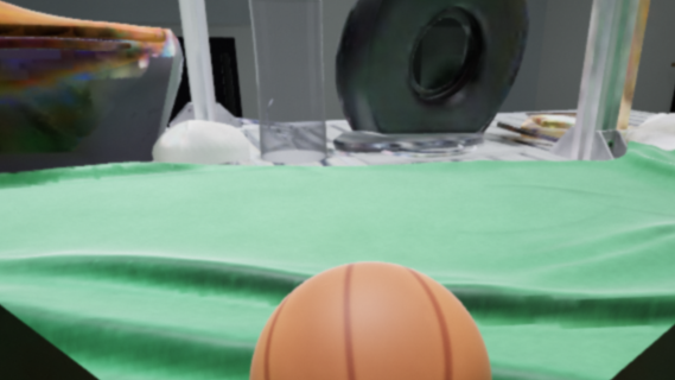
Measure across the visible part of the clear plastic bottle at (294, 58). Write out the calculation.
Physical span ≈ 6.6 cm
Edge pixels: (255, 60), (322, 57)
Span in pixels = √((322 - 255)² + (60 - 57)²) = 67 px
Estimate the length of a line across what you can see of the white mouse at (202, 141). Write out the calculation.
Physical span ≈ 9.0 cm
Edge pixels: (156, 140), (249, 144)
Span in pixels = √((249 - 156)² + (144 - 140)²) = 93 px
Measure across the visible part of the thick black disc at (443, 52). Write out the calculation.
Physical span ≈ 21.7 cm
Edge pixels: (335, 50), (522, 55)
Span in pixels = √((522 - 335)² + (55 - 50)²) = 187 px
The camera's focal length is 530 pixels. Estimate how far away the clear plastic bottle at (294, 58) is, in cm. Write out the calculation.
Distance = focal length · physical span / span in pixels = 530 · 6.6 / 67 = 52.2 cm
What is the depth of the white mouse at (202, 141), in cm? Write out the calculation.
Distance = focal length · physical span / span in pixels = 530 · 9.0 / 93 = 51.3 cm
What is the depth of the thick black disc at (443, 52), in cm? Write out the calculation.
Distance = focal length · physical span / span in pixels = 530 · 21.7 / 187 = 61.5 cm
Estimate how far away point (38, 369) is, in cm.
6.4
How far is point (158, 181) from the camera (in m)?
0.44
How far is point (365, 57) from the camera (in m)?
0.59
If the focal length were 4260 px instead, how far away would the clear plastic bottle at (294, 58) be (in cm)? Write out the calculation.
Distance = focal length · physical span / span in pixels = 4260 · 6.6 / 67 = 419.6 cm
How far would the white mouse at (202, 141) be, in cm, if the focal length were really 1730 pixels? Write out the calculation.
Distance = focal length · physical span / span in pixels = 1730 · 9.0 / 93 = 167.4 cm
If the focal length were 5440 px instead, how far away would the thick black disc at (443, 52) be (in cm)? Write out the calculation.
Distance = focal length · physical span / span in pixels = 5440 · 21.7 / 187 = 631.3 cm
